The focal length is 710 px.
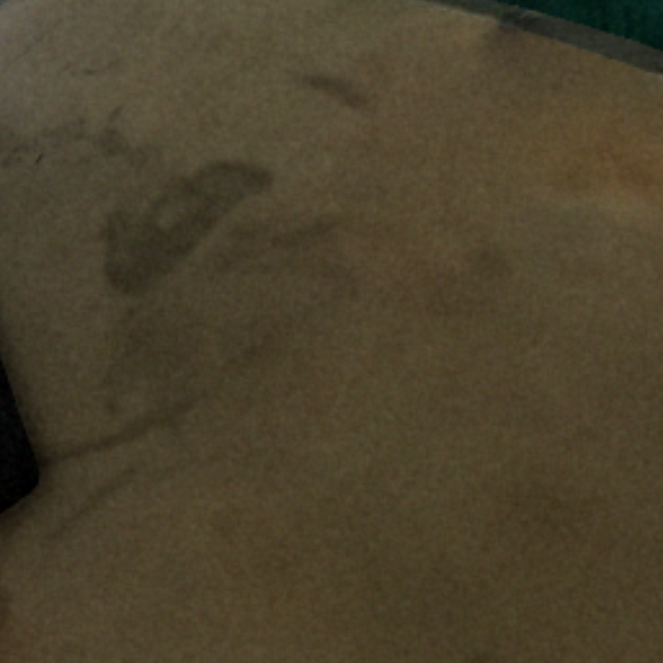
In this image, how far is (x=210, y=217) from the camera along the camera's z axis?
1.023 ft

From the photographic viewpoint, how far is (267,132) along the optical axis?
0.338m

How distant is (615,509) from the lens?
0.190m

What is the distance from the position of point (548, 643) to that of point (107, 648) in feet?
0.441

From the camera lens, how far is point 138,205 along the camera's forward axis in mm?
334

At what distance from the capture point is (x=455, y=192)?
0.279m

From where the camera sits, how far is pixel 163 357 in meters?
0.270

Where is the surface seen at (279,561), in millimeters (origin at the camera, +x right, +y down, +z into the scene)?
(-14, 69, 208)

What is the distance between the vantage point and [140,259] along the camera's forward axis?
30.9 cm

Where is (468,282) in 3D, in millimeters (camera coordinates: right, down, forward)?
(49, -17, 251)

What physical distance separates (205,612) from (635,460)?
0.137m

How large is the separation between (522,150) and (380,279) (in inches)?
3.36

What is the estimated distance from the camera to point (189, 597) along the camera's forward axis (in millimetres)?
208

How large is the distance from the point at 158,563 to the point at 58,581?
4.0cm

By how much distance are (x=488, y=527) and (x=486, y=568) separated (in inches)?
0.49

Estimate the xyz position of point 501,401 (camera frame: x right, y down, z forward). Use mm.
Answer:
(54, 21, 220)

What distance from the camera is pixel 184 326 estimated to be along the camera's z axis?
0.908 ft
